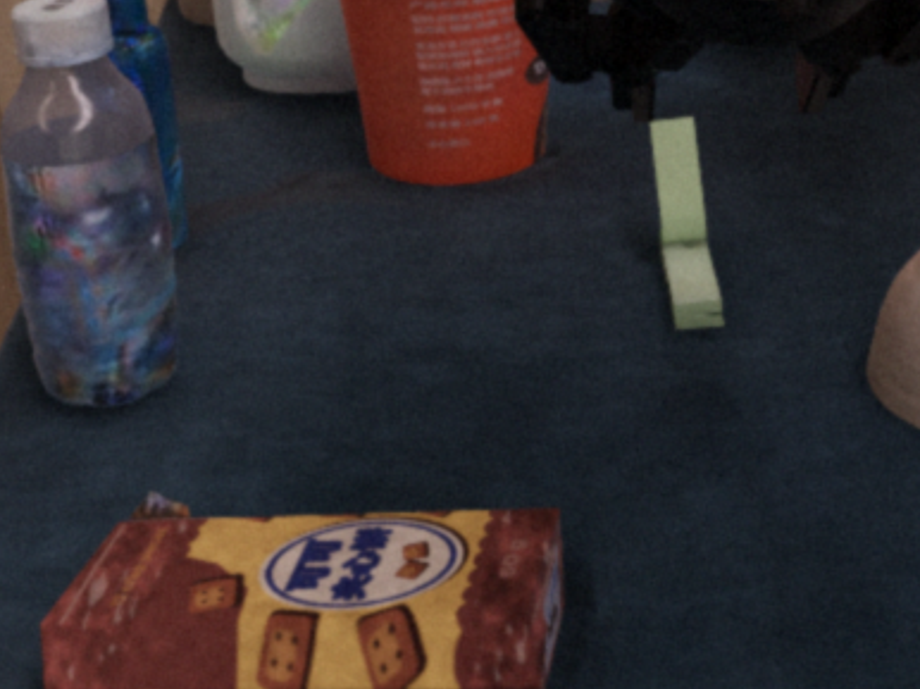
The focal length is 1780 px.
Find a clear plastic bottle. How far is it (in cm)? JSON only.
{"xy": [70, 232], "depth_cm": 64.0}
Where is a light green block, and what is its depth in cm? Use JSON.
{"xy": [680, 263], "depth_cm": 75.2}
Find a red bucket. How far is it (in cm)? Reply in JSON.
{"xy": [442, 39], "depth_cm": 81.6}
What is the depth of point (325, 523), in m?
0.55
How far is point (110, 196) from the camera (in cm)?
64.0
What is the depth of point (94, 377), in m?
0.67
